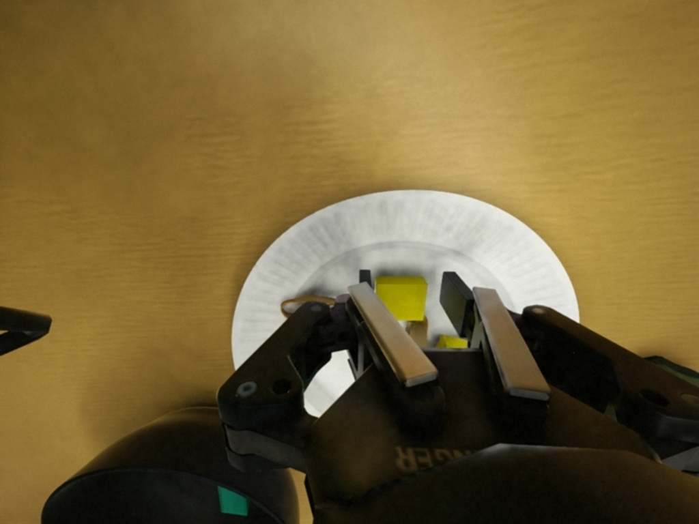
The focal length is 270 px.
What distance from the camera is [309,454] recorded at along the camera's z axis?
0.064 m

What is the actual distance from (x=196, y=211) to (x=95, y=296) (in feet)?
0.342

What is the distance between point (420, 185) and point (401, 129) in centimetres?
3.3

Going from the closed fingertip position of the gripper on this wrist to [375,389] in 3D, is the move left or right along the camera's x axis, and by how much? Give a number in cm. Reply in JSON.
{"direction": "left", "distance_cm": 2.7}

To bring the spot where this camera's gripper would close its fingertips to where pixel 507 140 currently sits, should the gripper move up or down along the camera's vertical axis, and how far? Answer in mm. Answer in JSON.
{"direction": "up", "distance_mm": 82}

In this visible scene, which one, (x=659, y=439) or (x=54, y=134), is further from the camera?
(x=54, y=134)

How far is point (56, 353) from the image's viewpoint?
213 mm

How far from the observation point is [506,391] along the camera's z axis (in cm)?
6.7

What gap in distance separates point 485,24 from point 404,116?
0.180 feet

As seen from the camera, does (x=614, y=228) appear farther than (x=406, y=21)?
Yes

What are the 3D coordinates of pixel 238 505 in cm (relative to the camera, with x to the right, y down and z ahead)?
(-8.6, 19.0, 21.3)

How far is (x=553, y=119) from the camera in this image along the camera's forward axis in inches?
5.87

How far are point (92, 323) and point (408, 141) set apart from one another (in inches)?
10.06

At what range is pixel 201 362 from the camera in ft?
0.699

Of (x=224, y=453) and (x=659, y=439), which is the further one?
(x=224, y=453)

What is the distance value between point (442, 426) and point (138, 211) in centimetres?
20.1

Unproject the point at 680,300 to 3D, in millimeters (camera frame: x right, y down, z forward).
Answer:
(226, 26, 186)

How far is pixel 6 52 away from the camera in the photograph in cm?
14.4

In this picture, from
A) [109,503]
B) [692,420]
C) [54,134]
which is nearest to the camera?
[692,420]

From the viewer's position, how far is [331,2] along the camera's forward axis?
0.438 ft

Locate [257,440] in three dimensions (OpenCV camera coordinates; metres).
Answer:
(-0.025, 0.048, 0.074)

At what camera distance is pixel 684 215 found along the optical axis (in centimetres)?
16.6

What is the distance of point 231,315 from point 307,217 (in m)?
0.103

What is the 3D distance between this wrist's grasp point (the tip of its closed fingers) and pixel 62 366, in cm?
27.7

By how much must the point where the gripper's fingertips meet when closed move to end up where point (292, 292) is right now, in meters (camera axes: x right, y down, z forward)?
(-0.071, 0.005, 0.002)

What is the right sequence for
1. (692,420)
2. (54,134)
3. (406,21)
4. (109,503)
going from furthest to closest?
(109,503) → (54,134) → (406,21) → (692,420)

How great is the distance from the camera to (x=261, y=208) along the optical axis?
17.0cm
